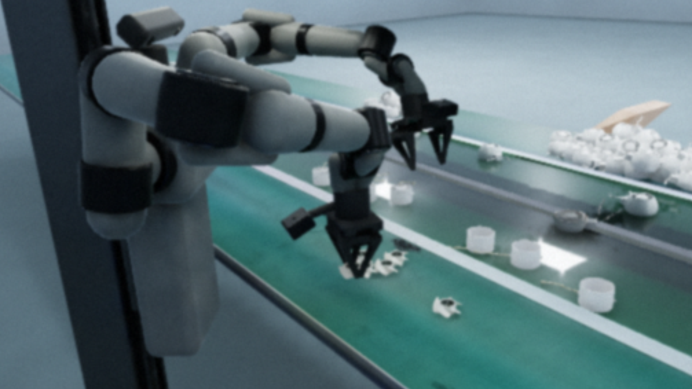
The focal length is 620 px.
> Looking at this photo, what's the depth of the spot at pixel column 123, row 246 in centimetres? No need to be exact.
99 cm
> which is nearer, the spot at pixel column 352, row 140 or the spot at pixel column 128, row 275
the spot at pixel column 352, row 140
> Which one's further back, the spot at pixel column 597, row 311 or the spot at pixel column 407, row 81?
the spot at pixel column 407, row 81
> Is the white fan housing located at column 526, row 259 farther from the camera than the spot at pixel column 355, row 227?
yes
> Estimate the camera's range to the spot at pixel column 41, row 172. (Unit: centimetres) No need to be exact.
97 cm
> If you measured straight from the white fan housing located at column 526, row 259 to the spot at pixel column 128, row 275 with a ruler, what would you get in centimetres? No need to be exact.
67 cm
